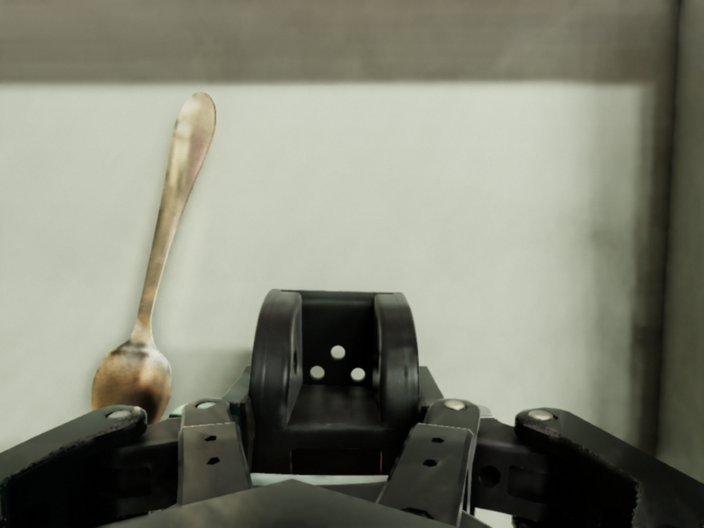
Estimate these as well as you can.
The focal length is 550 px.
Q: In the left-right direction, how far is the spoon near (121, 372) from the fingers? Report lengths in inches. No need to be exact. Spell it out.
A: four inches to the left
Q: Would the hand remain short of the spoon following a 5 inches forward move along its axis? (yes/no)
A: no
